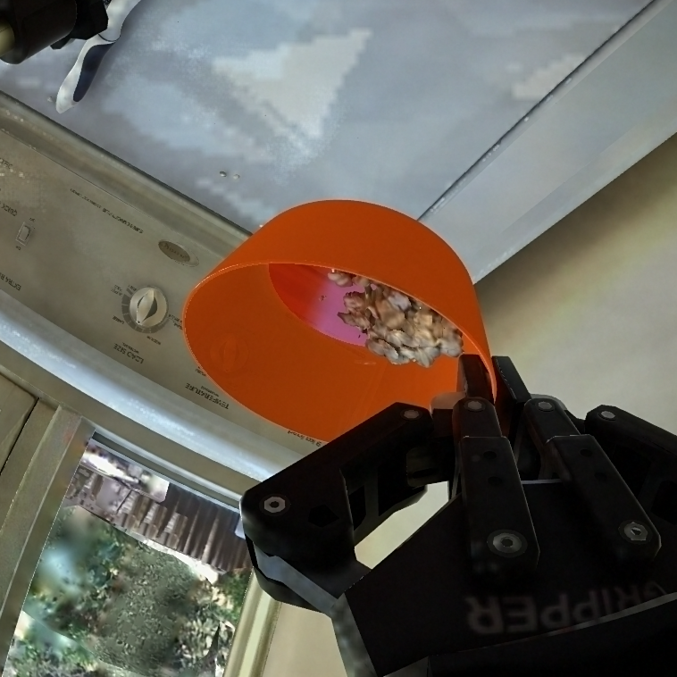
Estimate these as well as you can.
### Would the gripper still be short of the load size knob at (143, 310) after advancing 10cm in the direction it points?
(a) No
(b) Yes
(b) Yes

### Where does the load size knob at (143, 310) sit, left or right, with respect to the gripper?
(a) left
(b) right
(a) left

